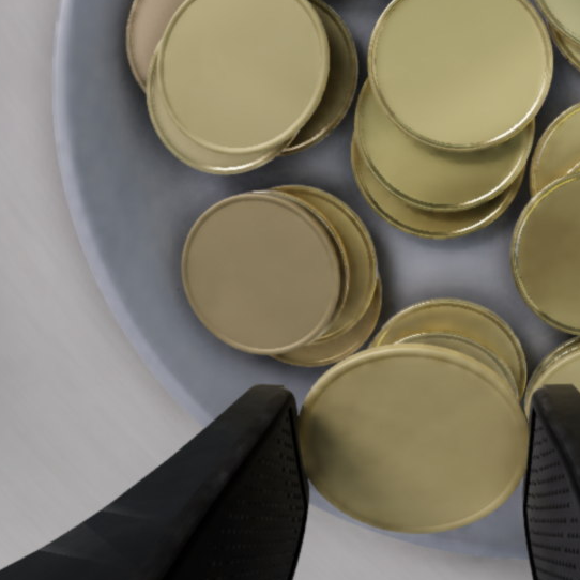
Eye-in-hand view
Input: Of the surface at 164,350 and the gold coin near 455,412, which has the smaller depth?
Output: gold coin near 455,412
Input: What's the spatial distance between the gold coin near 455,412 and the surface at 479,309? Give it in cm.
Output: 4.2
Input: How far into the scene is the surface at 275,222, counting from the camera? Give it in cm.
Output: 11.9
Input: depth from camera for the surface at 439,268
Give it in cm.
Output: 12.2
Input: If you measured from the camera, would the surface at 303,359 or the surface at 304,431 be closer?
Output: surface at 304,431
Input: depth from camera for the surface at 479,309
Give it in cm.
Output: 11.7
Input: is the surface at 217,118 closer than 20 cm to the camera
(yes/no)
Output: yes
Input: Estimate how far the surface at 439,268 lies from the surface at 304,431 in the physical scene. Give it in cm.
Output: 5.2
